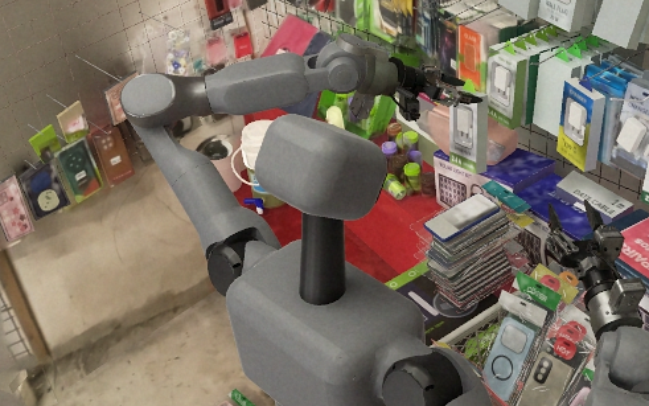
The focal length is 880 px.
Question: How far from the camera would you say the phone case packaging at column 509, row 233 is?
Answer: About 1.88 m.

Question: What's the range from the camera to the packets at column 547, row 291?
Answer: About 1.72 m.

Question: Which of these is closer to the viewer: the spot at pixel column 250, row 230 or the spot at pixel column 606, row 335?
Answer: The spot at pixel column 606, row 335.

Question: Can you tell how far the spot at pixel column 184, row 204 is from the camera?
Answer: About 1.55 m.

Question: The spot at pixel column 578, row 101 — depth?
Answer: About 1.70 m.

Question: The phone case packaging at column 509, row 233 and the packets at column 547, row 291: distance?
Answer: About 0.20 m.

Question: Distance of the charger blister pack at column 628, row 131 from the lens?
Answer: About 1.65 m.

